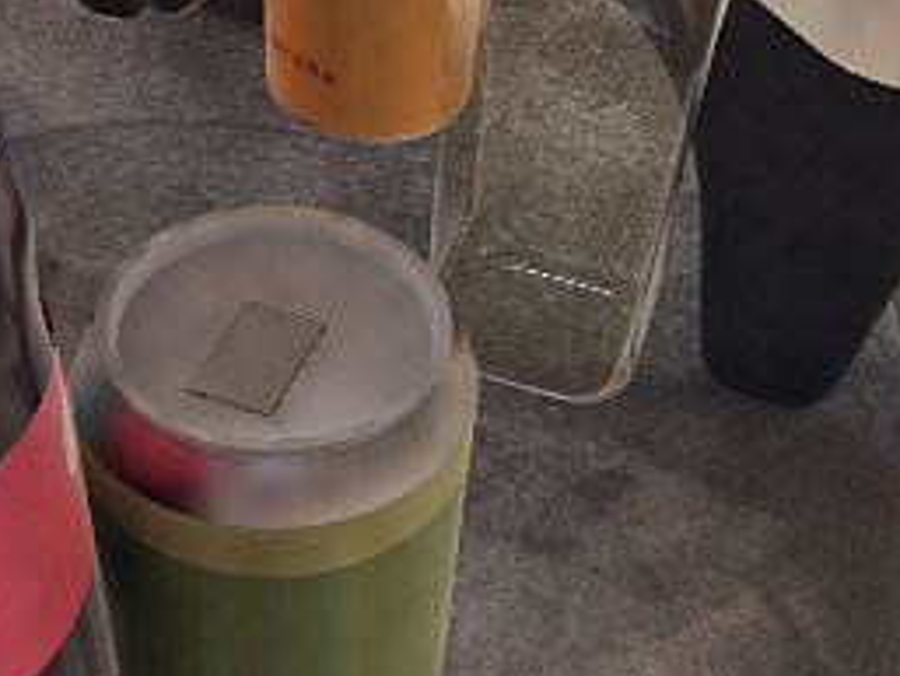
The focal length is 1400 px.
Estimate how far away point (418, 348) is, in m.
0.228
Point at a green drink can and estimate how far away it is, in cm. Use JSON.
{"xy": [271, 506], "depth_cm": 20.9}
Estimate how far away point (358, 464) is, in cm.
21.2
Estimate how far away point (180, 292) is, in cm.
23.0
